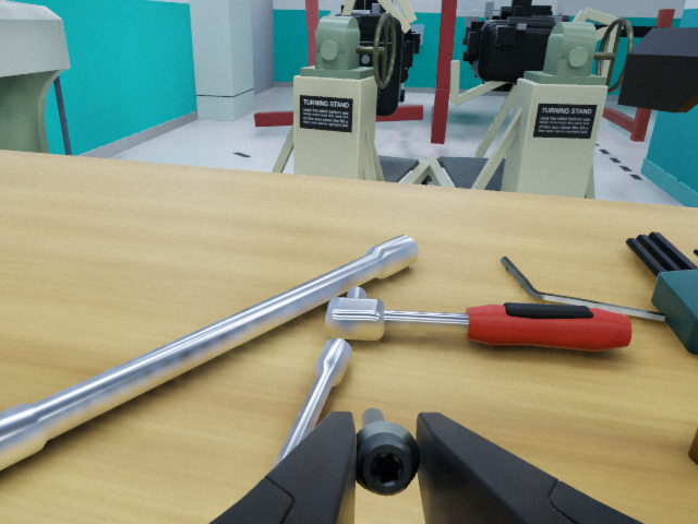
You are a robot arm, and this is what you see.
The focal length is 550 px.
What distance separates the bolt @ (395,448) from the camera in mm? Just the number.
95

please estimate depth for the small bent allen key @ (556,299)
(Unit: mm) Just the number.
328

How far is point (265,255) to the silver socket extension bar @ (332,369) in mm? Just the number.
157

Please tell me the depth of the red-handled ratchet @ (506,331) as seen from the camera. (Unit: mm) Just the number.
273

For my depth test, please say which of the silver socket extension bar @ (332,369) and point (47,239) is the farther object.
point (47,239)

